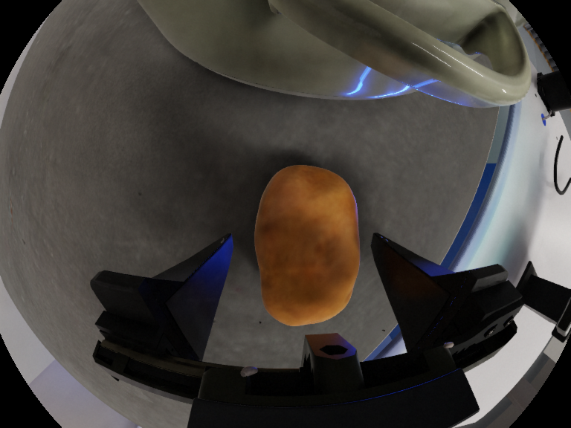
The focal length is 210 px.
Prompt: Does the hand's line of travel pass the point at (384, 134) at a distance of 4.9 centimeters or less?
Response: no

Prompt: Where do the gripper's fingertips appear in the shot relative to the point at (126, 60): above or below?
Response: below

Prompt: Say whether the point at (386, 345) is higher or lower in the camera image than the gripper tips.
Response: lower

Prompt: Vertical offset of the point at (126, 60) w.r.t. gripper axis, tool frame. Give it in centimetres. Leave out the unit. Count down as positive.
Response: -14.8

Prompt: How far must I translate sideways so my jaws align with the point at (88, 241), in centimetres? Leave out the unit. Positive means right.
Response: -21.0

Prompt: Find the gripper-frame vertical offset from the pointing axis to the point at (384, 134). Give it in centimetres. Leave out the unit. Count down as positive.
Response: -6.6

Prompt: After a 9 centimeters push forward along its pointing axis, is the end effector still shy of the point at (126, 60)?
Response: no

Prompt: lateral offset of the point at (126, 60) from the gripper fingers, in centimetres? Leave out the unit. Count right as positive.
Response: -16.0

